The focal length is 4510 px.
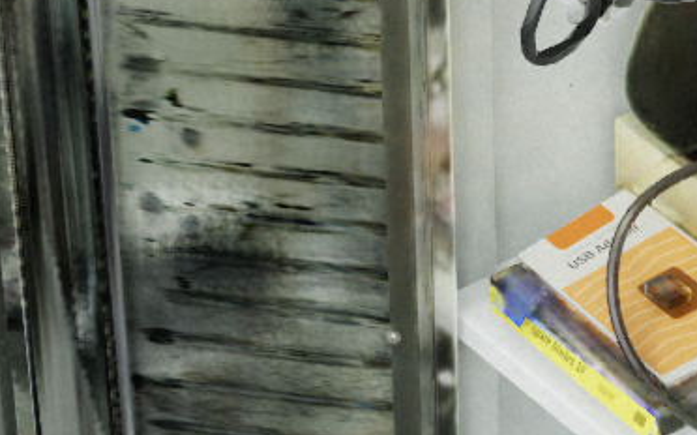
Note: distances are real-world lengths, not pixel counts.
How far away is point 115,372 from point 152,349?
2.3cm

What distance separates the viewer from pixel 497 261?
231.2 centimetres

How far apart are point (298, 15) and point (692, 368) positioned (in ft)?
0.84

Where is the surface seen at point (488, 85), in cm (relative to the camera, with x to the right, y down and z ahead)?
(6.9, -6.6, 223.7)

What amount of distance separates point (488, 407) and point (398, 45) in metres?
0.29

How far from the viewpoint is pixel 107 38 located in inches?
86.25

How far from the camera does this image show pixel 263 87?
218.7 cm

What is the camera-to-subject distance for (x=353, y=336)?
2267 mm

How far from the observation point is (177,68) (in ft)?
7.19

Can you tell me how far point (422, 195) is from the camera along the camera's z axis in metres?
2.21

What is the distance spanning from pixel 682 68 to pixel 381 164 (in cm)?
16.8

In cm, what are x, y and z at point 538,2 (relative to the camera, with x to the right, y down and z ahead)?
(6.7, -7.5, 157.9)

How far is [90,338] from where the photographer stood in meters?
2.29

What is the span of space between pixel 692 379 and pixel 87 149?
31.7 centimetres

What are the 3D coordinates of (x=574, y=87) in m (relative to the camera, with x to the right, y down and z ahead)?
(0.114, -0.066, 2.283)

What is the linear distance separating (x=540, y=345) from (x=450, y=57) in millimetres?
165

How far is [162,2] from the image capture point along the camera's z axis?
2171 mm

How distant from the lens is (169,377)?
231.0 centimetres
